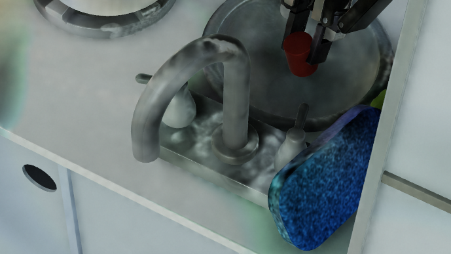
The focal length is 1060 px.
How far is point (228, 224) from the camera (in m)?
0.794
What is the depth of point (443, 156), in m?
0.614
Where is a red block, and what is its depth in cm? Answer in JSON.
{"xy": [293, 52], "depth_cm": 88.9}
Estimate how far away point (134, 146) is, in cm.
71.2
